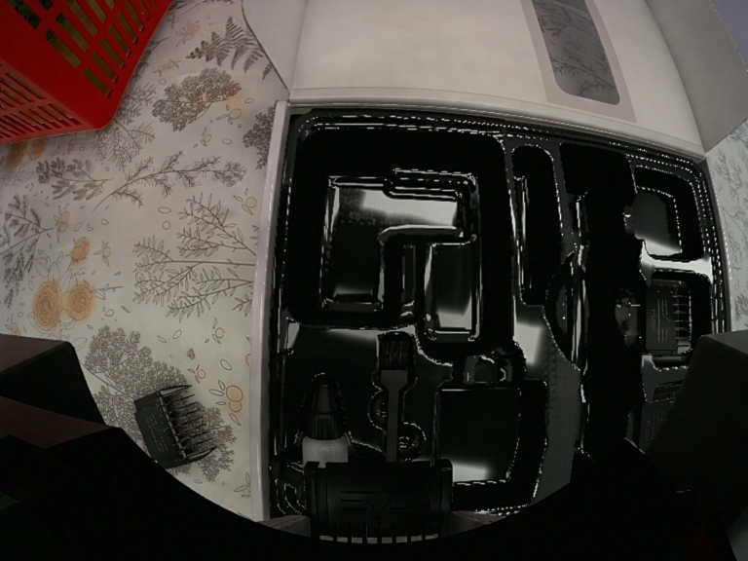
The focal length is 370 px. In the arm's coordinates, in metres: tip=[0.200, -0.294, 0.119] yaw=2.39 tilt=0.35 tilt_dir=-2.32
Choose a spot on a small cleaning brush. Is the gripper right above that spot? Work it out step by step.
Small cleaning brush: pixel (395, 379)
Going straight down, the gripper lands at: (377, 465)
Gap right in the picture ≈ 0.008 m
Gap up in the picture ≈ 0.041 m
Picture right, in the arm's axes = (cos(yaw), sin(yaw)) = (cos(2.39), sin(2.39)) = (-0.731, 0.683)
Picture up, in the arm's axes = (-sin(yaw), cos(yaw)) = (-0.683, -0.731)
Move = gap right * picture right + gap up * picture up = 0.008 * (-0.731, 0.683) + 0.041 * (-0.683, -0.731) = (-0.034, -0.025) m
Goal = tip + move = (0.200, -0.294) + (-0.034, -0.025) = (0.166, -0.319) m
Length of the move = sqrt((-0.034)^2 + (-0.025)^2) = 0.042 m
Lined up (within 0.02 m)? 0.042 >= 0.02, so no
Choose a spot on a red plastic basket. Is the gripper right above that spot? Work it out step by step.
Red plastic basket: pixel (69, 82)
Going straight down, the gripper lands at: (377, 465)
Gap right in the picture ≈ -0.205 m
Gap up in the picture ≈ 0.216 m
Picture right, in the arm's axes = (cos(yaw), sin(yaw)) = (cos(2.39), sin(2.39)) = (-0.731, 0.683)
Picture up, in the arm's axes = (-sin(yaw), cos(yaw)) = (-0.683, -0.731)
Move = gap right * picture right + gap up * picture up = -0.205 * (-0.731, 0.683) + 0.216 * (-0.683, -0.731) = (0.002, -0.298) m
Goal = tip + move = (0.200, -0.294) + (0.002, -0.298) = (0.202, -0.592) m
Length of the move = sqrt(0.002^2 + (-0.298)^2) = 0.298 m
Lined up (within 0.02 m)? 0.298 >= 0.02, so no
